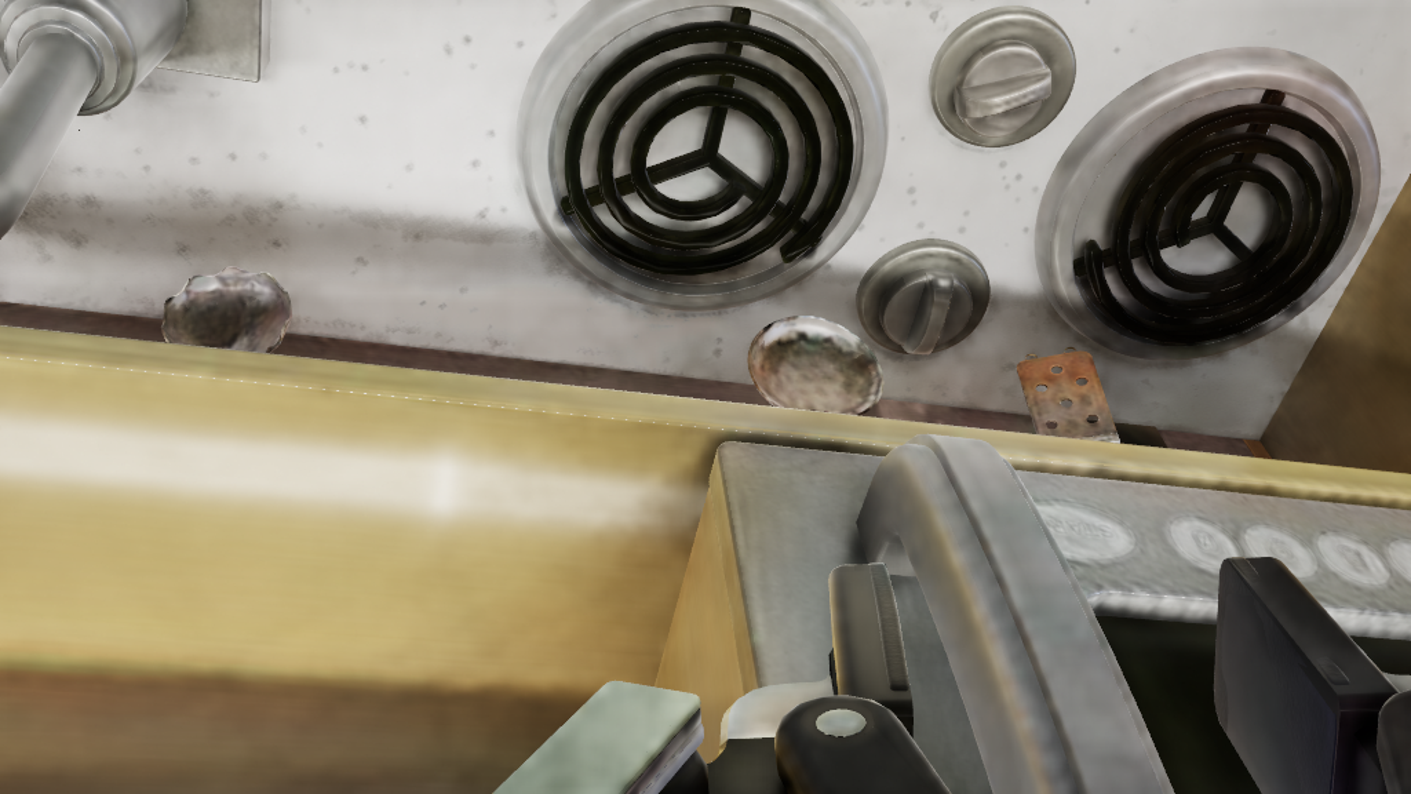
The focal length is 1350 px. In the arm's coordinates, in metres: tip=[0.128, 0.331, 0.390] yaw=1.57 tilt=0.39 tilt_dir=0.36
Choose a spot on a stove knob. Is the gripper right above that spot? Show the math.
Stove knob: at (994, 97)
Where the gripper would land: above the image
Offset right in the image: about 0.086 m
Offset up in the image: about -0.081 m
Image right, in the arm's axes = (cos(yaw), sin(yaw)) = (cos(1.57), sin(1.57)) = (0.001, 1.000)
Image up, in the arm's axes = (-sin(yaw), cos(yaw)) = (-1.000, 0.001)
Move = offset right * image right + offset up * image up = 0.086 * (0.001, 1.000) + (-0.081) * (-1.000, 0.001) = (0.081, 0.086) m
Goal = tip + move = (0.128, 0.331) + (0.081, 0.086) = (0.209, 0.417) m
Distance to move = sqrt(0.081^2 + 0.086^2) = 0.118 m
Lined up (within 0.02 m)? 0.118 >= 0.02, so no
